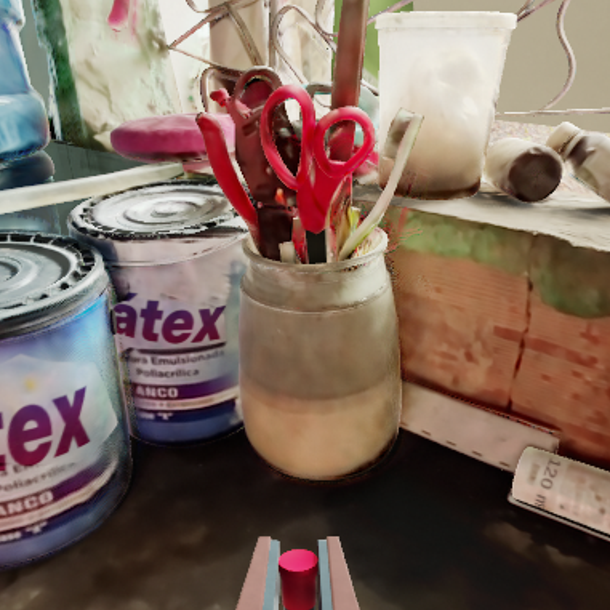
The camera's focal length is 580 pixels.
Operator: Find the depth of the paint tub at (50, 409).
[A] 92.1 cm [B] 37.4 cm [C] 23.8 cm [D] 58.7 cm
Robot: [B] 37.4 cm
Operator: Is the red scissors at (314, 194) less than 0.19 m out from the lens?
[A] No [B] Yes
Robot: [A] No
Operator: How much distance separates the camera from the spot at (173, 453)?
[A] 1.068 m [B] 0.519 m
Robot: [B] 0.519 m
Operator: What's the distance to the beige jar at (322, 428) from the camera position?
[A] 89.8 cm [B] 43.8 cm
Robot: [B] 43.8 cm
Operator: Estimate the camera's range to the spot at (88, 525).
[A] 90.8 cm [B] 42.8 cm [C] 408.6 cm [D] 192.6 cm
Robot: [B] 42.8 cm
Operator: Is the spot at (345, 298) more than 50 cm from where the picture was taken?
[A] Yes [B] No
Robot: [B] No
